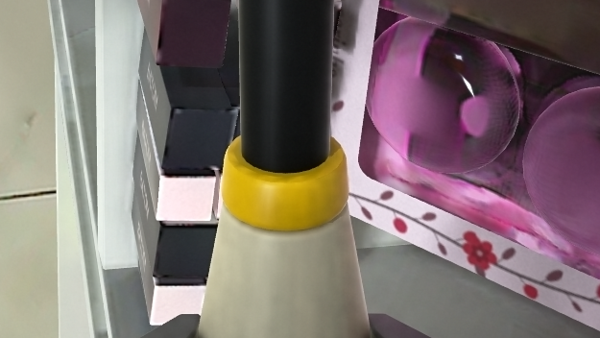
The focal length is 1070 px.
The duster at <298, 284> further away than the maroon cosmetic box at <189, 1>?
Nope.
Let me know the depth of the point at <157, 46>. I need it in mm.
The camera is separated from the point at <157, 46> by 350 millimeters.
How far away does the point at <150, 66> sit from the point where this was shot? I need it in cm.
The camera sees the point at <150, 66> at a depth of 40.3 centimeters.
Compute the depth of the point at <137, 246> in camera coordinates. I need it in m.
In this image, the depth of the point at <137, 246> is roughly 0.446 meters.
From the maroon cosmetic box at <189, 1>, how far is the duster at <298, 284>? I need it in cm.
Taking depth into account, the maroon cosmetic box at <189, 1> and the duster at <298, 284> are 19.3 centimeters apart.
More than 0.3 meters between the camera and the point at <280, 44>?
Nope.
